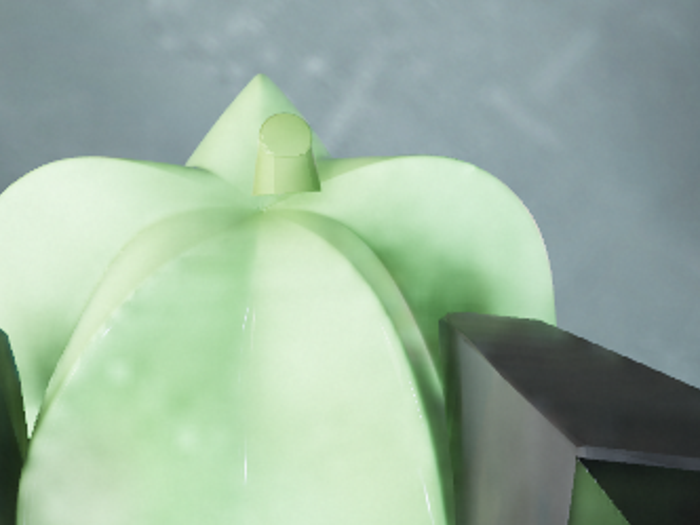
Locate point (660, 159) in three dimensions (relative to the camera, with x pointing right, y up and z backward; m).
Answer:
(0.057, 0.019, -0.264)

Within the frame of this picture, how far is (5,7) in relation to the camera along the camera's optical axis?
0.257m

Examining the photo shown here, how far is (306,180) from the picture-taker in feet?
0.326

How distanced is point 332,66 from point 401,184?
6.35 inches

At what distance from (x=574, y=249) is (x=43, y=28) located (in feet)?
0.355

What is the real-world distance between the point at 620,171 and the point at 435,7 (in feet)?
0.154

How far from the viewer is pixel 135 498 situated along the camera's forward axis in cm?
9.6

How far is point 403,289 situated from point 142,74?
171 mm

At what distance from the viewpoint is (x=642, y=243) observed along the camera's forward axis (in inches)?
10.73

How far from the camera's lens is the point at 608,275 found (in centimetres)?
27.6

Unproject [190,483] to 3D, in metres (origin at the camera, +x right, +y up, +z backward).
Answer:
(-0.011, -0.015, -0.097)

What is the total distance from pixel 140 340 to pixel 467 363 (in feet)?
0.069

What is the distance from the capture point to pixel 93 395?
0.092 meters

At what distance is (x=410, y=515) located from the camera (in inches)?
3.67

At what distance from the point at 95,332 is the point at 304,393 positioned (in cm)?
1.4

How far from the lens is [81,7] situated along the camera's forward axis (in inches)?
10.08

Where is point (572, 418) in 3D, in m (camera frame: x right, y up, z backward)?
(0.012, -0.008, -0.076)

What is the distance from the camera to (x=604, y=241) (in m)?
0.273
